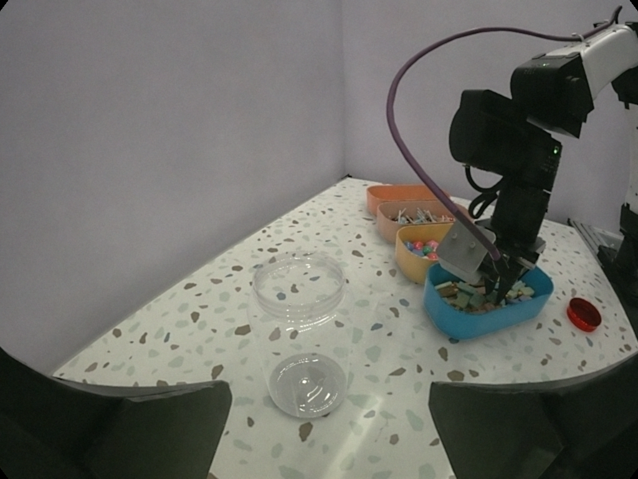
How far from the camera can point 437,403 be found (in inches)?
3.42

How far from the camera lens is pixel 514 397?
0.152 ft

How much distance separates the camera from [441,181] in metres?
0.725

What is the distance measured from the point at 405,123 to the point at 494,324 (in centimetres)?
62.9

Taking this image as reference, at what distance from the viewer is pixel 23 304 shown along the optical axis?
0.175 m

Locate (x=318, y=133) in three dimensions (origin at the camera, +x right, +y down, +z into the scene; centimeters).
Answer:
(-0.2, -27.8, 67.5)

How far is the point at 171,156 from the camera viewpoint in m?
0.341

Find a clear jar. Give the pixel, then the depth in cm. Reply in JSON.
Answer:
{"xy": [296, 344], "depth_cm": 14.1}

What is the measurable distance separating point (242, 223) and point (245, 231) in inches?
0.75

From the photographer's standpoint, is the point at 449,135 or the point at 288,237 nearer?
the point at 449,135

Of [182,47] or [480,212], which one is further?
[182,47]

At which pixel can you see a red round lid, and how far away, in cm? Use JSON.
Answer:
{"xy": [590, 315], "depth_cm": 24.7}

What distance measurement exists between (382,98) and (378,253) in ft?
1.716

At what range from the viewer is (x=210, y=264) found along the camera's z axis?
40.6 centimetres

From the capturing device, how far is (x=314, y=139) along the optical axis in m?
0.669

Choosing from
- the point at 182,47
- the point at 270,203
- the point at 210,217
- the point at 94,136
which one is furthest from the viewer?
the point at 270,203

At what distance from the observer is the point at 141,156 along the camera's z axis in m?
0.298

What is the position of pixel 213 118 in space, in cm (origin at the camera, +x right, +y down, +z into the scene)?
(-17.2, -19.8, 38.8)

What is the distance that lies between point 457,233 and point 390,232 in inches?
9.09
